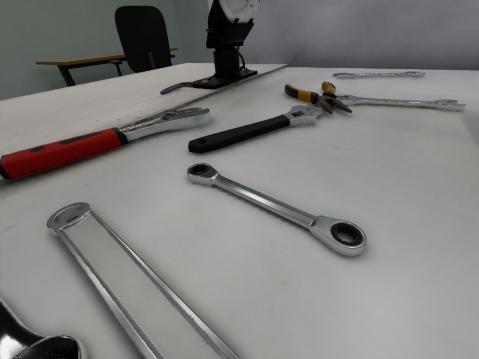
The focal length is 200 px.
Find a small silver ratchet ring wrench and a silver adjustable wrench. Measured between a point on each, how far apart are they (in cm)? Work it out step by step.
Small silver ratchet ring wrench: at (325, 224), depth ≈ 12.1 cm
Silver adjustable wrench: at (157, 310), depth ≈ 8.6 cm
Difference across the image ≈ 9.0 cm
Depth difference = 12.1 − 8.6 = 3.5 cm
Distance = √(difference across the image² + depth difference²) = √(9.0² + 3.5²) = 9.7 cm
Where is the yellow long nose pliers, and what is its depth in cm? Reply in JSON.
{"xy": [293, 91], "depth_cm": 35.8}
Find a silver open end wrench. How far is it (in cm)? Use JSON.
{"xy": [439, 103], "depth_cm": 27.8}
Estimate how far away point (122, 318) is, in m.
0.083
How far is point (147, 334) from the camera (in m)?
0.079
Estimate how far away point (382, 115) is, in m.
0.273
